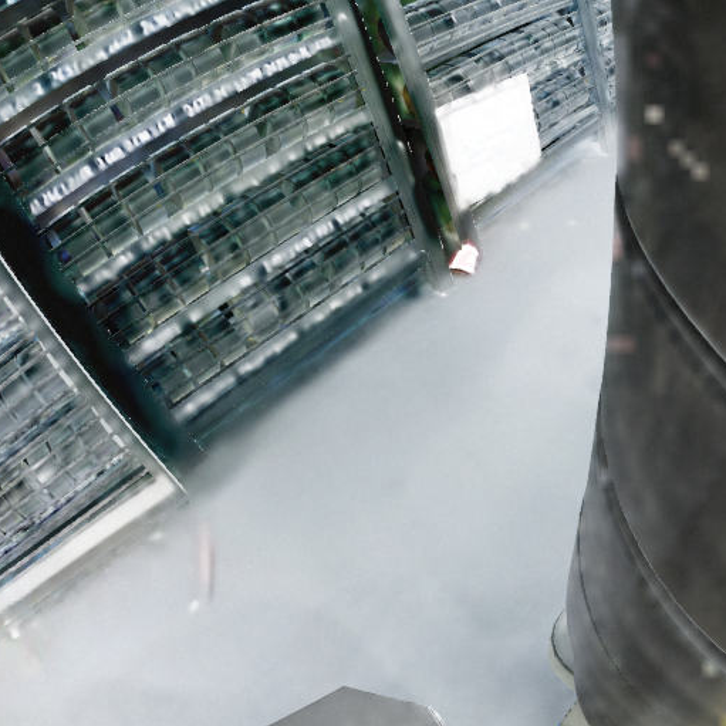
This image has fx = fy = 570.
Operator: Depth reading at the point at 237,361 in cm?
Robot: 105.2 centimetres
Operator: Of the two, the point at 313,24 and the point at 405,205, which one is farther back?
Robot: The point at 405,205
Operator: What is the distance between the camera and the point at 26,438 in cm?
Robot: 80.1 centimetres
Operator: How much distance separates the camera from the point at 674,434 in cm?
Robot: 5.1 centimetres
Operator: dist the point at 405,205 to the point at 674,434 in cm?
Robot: 107.9 centimetres
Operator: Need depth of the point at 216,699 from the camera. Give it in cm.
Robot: 73.7 centimetres
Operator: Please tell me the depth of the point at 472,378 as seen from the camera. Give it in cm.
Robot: 103.3 centimetres
